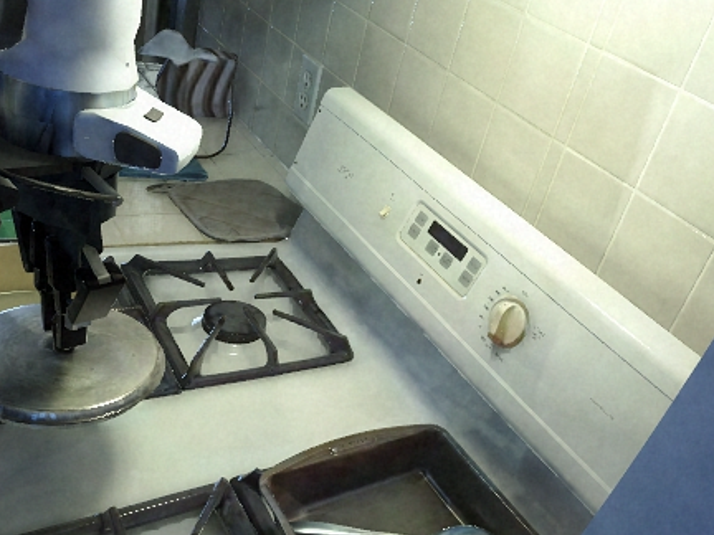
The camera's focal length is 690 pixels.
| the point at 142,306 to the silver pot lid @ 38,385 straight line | 33 cm. |
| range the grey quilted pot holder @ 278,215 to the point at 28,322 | 58 cm. |
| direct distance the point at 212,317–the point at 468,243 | 36 cm. |
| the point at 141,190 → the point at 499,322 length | 70 cm. |
